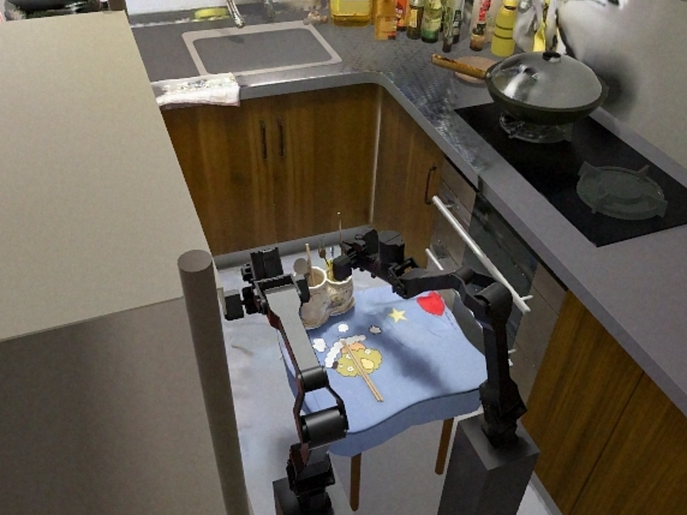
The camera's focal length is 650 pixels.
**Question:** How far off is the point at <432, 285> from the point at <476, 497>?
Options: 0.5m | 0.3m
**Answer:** 0.5m

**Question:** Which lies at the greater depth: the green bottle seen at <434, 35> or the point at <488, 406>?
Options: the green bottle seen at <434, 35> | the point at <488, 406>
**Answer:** the green bottle seen at <434, 35>

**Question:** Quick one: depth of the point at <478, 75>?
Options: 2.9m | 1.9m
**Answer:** 1.9m

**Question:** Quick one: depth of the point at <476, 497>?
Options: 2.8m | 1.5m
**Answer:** 1.5m

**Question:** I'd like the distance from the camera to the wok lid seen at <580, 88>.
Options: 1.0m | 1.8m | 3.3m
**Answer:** 1.8m

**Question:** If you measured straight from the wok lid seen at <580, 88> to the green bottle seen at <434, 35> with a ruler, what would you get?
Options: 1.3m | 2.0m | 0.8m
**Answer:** 0.8m

